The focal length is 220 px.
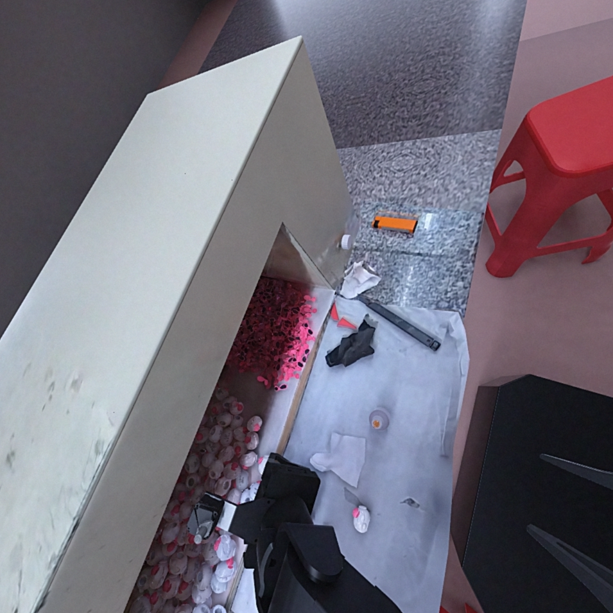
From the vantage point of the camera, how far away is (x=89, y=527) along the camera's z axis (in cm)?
14.0

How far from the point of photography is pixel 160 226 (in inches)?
7.89

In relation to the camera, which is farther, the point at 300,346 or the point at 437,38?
the point at 437,38

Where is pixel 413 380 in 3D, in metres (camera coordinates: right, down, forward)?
(0.161, 0.113, 0.328)

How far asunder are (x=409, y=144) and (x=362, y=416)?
0.547 metres

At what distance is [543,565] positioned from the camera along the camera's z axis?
1.648 ft

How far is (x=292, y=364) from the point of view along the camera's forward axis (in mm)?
391

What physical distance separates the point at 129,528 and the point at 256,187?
11.33 inches

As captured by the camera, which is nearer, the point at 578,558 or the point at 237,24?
the point at 578,558

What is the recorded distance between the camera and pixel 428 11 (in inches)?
22.86

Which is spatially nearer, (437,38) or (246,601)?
(246,601)

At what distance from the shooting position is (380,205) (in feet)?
1.480

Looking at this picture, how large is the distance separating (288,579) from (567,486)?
0.788 meters

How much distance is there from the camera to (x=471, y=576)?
54.1cm

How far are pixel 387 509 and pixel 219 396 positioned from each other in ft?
1.040

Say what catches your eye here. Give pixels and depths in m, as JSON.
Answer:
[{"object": "white tissue scrap", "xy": [345, 452], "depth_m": 0.330}, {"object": "red stool", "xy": [559, 169], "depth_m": 0.567}, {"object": "crumpled white tissue", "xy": [353, 286], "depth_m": 0.415}, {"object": "orange lighter", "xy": [393, 225], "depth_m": 0.413}, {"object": "black rag", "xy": [359, 343], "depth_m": 0.358}]

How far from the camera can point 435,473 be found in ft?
0.931

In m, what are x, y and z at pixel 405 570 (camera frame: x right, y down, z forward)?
(0.123, 0.331, 0.265)
